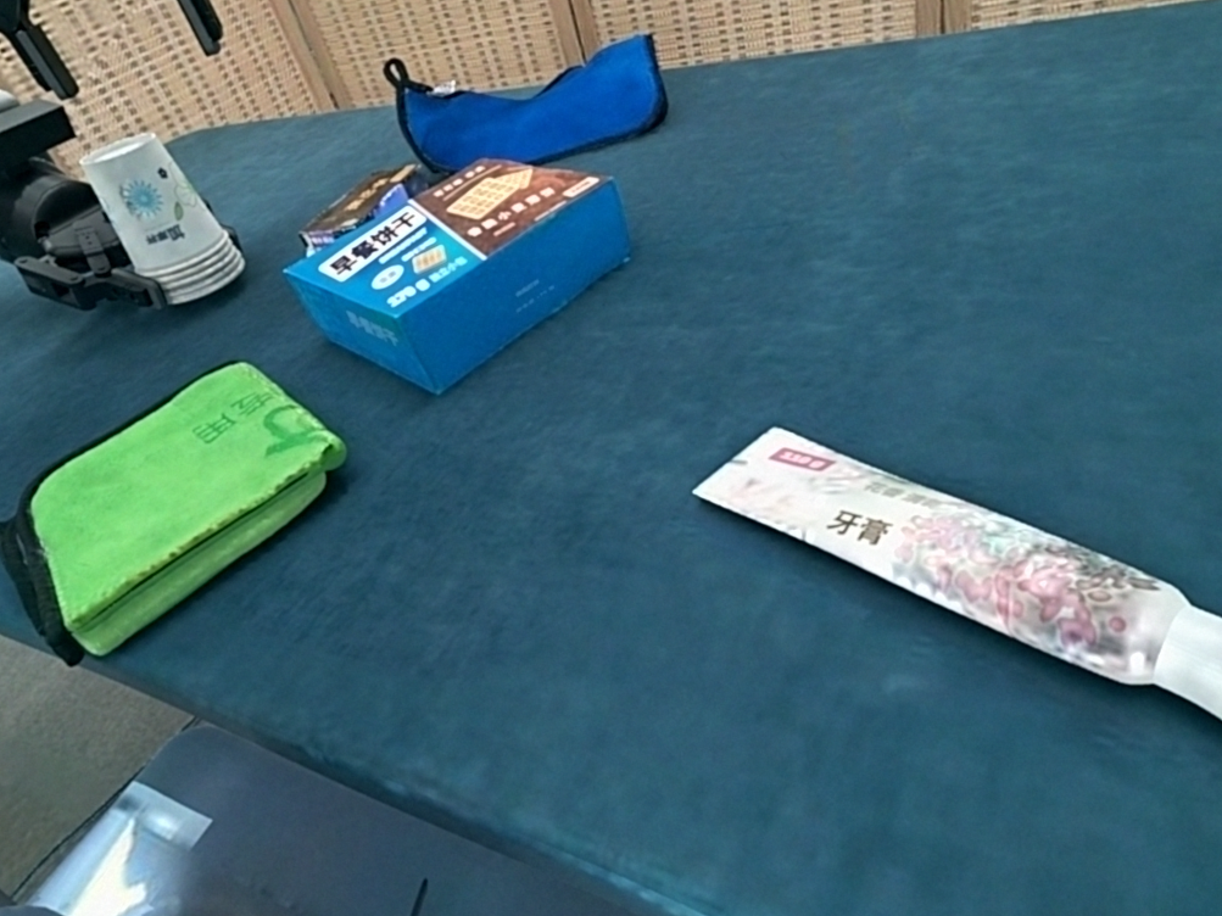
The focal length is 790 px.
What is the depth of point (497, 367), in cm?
43.9
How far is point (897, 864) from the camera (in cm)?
20.6
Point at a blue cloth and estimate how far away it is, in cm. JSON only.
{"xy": [624, 76], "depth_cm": 67.8}
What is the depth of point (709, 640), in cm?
27.1
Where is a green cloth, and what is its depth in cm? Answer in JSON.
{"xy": [82, 565], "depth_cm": 34.3}
